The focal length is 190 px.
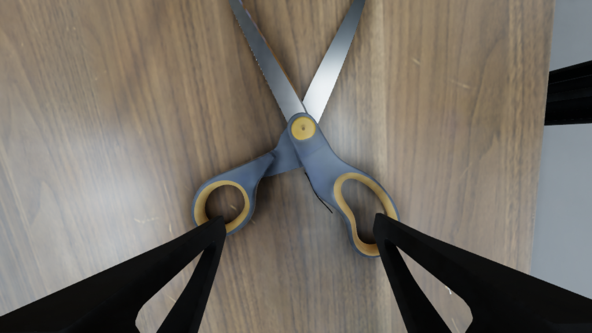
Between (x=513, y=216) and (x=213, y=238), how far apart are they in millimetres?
208

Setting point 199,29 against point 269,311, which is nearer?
point 199,29

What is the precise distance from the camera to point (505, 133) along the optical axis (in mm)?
132

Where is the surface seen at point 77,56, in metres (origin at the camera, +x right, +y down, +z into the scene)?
(-0.151, -0.075, 0.130)

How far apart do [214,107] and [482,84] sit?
0.601ft

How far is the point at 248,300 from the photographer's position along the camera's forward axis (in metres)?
0.156

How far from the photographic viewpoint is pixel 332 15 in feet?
0.404

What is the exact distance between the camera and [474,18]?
122 millimetres

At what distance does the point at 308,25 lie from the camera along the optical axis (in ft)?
0.408

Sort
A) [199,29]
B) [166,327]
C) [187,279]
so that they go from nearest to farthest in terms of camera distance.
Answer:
[166,327], [199,29], [187,279]

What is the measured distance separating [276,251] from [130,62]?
0.171m

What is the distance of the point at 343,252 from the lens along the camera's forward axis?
148 millimetres

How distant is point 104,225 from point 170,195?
0.196 feet

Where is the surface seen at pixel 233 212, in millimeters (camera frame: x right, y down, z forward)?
(-48, 35, 145)

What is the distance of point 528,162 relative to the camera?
134 mm

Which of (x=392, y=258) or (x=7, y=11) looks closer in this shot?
(x=392, y=258)

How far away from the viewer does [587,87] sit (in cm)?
31.2
